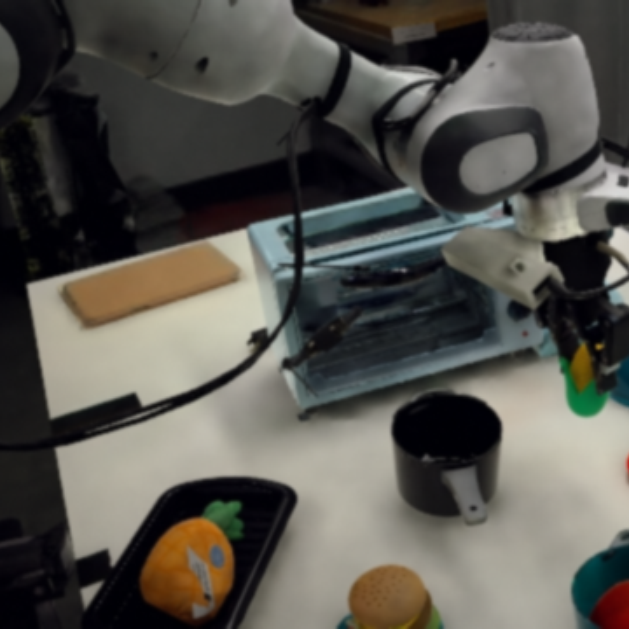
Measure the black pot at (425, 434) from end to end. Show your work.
True span ≈ 13.7 cm
Edges: (440, 517), (449, 389)
Span in the image = sqrt((449 - 440)^2 + (517 - 389)^2) = 128 px
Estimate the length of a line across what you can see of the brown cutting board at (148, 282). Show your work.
True span ≈ 26.6 cm
Edges: (69, 308), (228, 257)
Span in the image = sqrt((228 - 69)^2 + (308 - 257)^2) = 167 px
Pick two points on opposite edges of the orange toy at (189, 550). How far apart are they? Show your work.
True span ≈ 7.7 cm
Edges: (160, 536), (233, 572)
Span in the image = sqrt((233 - 160)^2 + (572 - 536)^2) = 81 px
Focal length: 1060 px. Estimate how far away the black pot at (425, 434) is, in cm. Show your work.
Depth = focal length * true span / span in the image = 1060 * 13.7 / 128 = 113.5 cm
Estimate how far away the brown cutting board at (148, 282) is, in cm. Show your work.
Depth = focal length * true span / span in the image = 1060 * 26.6 / 167 = 168.8 cm
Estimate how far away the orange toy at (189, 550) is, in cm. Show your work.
Depth = focal length * true span / span in the image = 1060 * 7.7 / 81 = 100.8 cm
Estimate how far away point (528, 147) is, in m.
0.856
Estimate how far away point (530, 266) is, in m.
0.889
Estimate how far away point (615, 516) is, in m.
1.059
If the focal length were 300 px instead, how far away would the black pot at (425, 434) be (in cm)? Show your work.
Depth = focal length * true span / span in the image = 300 * 13.7 / 128 = 32.1 cm
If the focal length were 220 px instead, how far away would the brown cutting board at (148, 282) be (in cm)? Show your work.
Depth = focal length * true span / span in the image = 220 * 26.6 / 167 = 35.0 cm
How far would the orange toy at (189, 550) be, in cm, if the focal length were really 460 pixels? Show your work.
Depth = focal length * true span / span in the image = 460 * 7.7 / 81 = 43.7 cm
